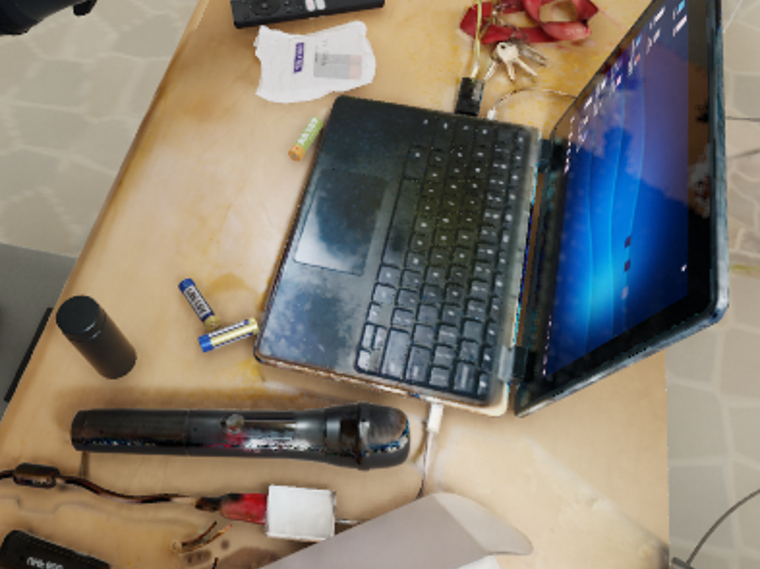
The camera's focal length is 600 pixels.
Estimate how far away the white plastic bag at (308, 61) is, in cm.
63.7
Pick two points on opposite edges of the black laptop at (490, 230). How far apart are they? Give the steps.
Real size ≈ 34.2 cm
Edge pixels: (257, 335), (725, 125)
Size in pixels = √((725 - 257)² + (335 - 125)²) = 513 px
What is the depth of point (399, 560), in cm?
36.8
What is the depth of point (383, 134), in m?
0.591
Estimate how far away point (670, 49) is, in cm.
40.4
